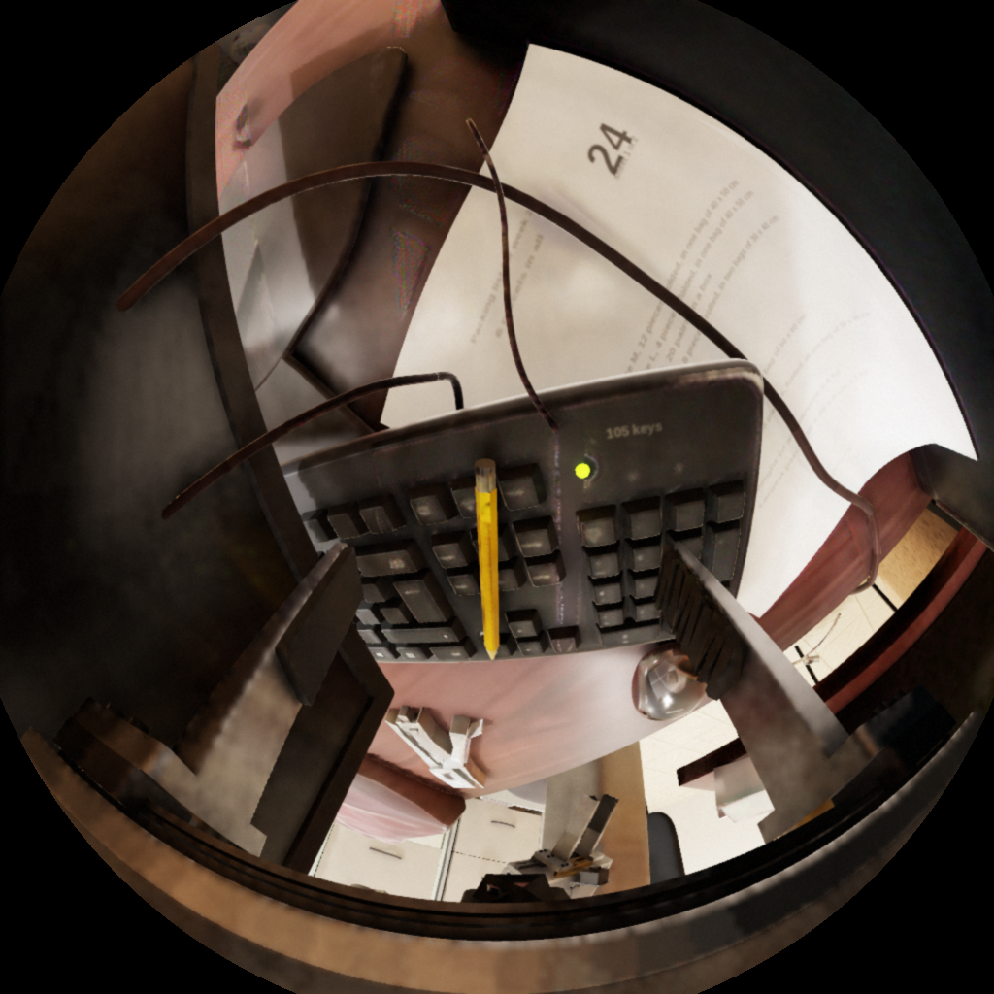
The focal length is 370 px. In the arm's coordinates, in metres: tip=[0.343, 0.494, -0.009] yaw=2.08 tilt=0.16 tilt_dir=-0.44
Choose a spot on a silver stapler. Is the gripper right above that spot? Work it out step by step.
Silver stapler: at (438, 745)
Going straight down, the gripper lands at: (521, 507)
Offset right in the picture: about -0.068 m
Offset up in the picture: about -0.269 m
Picture right, in the arm's axes = (cos(yaw), sin(yaw)) = (cos(2.08), sin(2.08)) = (-0.487, 0.873)
Picture up, in the arm's axes = (-sin(yaw), cos(yaw)) = (-0.873, -0.487)
Move = offset right * picture right + offset up * picture up = -0.068 * (-0.487, 0.873) + (-0.269) * (-0.873, -0.487) = (0.268, 0.072) m
Goal = tip + move = (0.343, 0.494) + (0.268, 0.072) = (0.611, 0.566) m
Length of the move = sqrt(0.268^2 + 0.072^2) = 0.278 m
Lined up (within 0.02 m)? 0.278 >= 0.02, so no
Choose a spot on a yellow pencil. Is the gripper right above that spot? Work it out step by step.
Yellow pencil: at (492, 636)
Going straight down, the gripper lands at: (521, 507)
Offset right in the picture: about -0.011 m
Offset up in the picture: about -0.072 m
Picture right, in the arm's axes = (cos(yaw), sin(yaw)) = (cos(2.08), sin(2.08)) = (-0.487, 0.873)
Picture up, in the arm's axes = (-sin(yaw), cos(yaw)) = (-0.873, -0.487)
Move = offset right * picture right + offset up * picture up = -0.011 * (-0.487, 0.873) + (-0.072) * (-0.873, -0.487) = (0.068, 0.025) m
Goal = tip + move = (0.343, 0.494) + (0.068, 0.025) = (0.411, 0.519) m
Length of the move = sqrt(0.068^2 + 0.025^2) = 0.072 m
Lined up (within 0.02 m)? 0.072 >= 0.02, so no
